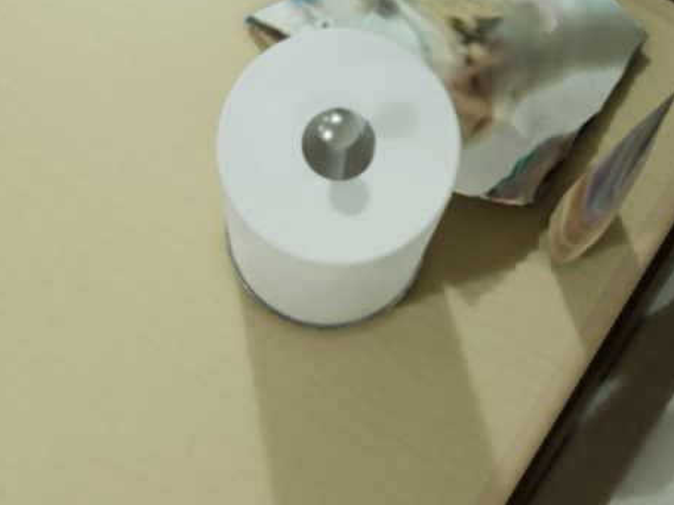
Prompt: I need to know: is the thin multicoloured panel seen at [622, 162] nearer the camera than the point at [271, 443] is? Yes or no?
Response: yes

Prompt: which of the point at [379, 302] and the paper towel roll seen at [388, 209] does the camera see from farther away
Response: the point at [379, 302]

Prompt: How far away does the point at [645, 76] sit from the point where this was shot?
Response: approximately 1.34 m

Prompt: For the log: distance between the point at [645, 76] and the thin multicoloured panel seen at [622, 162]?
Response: approximately 0.27 m

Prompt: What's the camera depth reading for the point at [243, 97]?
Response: approximately 1.03 m

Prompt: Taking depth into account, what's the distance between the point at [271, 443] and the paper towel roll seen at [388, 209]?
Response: approximately 0.32 m

